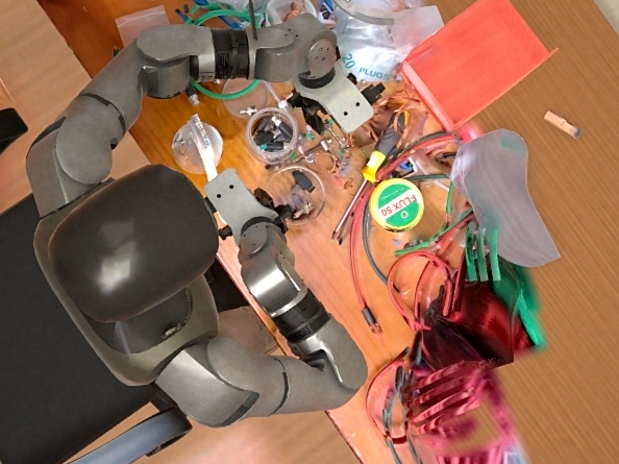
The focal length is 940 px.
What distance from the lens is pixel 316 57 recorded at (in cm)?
115.1

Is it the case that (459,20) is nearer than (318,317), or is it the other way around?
(318,317)

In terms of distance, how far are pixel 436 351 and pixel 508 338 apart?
10.5 cm

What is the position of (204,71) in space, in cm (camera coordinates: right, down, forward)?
(-12.3, -18.8, 110.4)

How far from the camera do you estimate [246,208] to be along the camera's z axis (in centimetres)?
118.2

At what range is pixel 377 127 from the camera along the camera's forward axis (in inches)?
51.88

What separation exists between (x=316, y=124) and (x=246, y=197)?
0.560 ft

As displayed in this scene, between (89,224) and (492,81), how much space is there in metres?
0.754

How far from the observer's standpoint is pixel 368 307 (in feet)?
4.262

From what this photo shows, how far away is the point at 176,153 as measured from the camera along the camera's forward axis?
1307mm

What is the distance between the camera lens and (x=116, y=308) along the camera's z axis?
0.782 meters

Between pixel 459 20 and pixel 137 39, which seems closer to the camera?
pixel 137 39

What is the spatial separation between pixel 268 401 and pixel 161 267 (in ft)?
0.919

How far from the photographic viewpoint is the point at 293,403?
102.7 centimetres

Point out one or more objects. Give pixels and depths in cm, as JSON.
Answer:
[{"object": "red bin", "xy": [490, 60], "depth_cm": 134.8}, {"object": "translucent grey bag", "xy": [490, 155], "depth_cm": 127.9}]

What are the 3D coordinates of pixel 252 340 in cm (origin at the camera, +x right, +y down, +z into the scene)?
(-8.7, 16.5, 142.9)

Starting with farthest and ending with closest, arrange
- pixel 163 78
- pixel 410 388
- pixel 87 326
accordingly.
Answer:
pixel 410 388 → pixel 163 78 → pixel 87 326

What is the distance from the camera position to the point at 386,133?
4.288 ft
